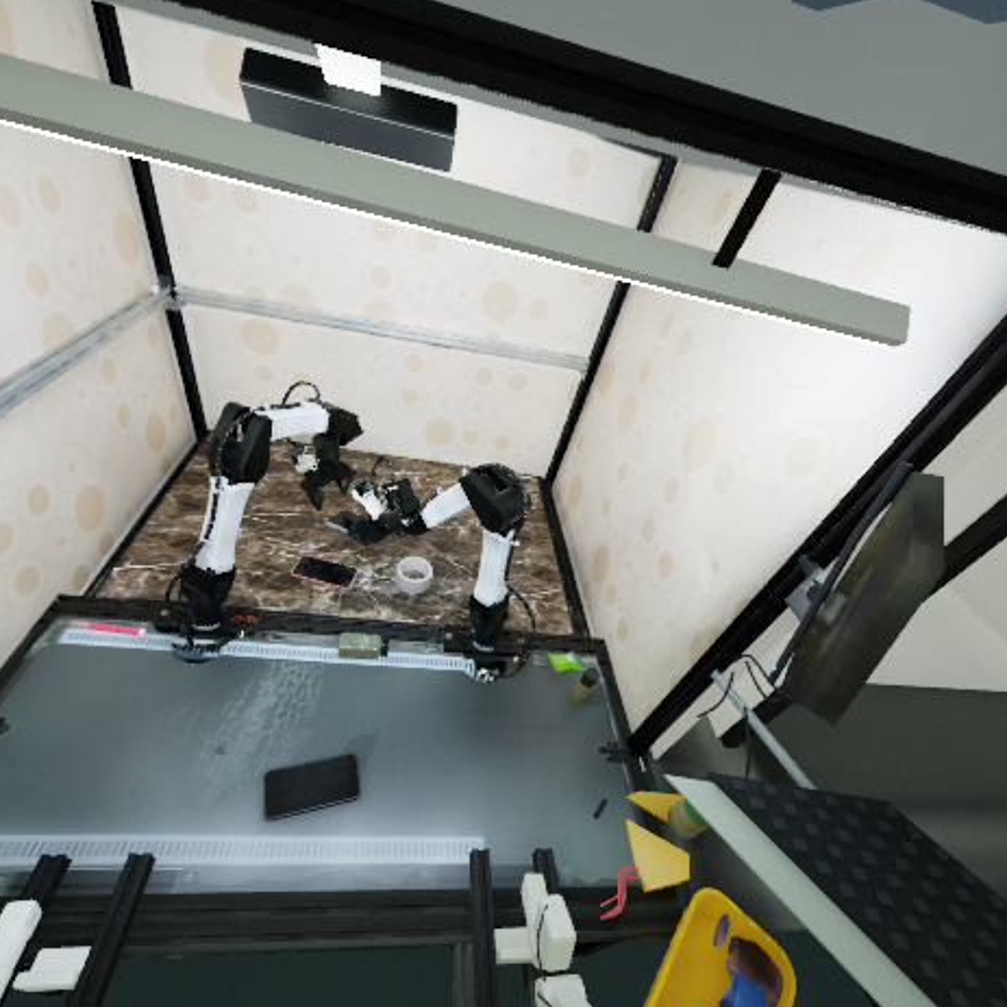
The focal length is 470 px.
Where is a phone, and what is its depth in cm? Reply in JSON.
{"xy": [305, 781], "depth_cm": 82.4}
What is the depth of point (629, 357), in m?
1.26
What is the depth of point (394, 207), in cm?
34.2
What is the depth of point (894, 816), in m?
0.63
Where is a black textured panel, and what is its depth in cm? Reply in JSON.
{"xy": [901, 905], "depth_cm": 54.5}
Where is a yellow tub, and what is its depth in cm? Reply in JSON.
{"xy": [712, 1001], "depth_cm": 72.4}
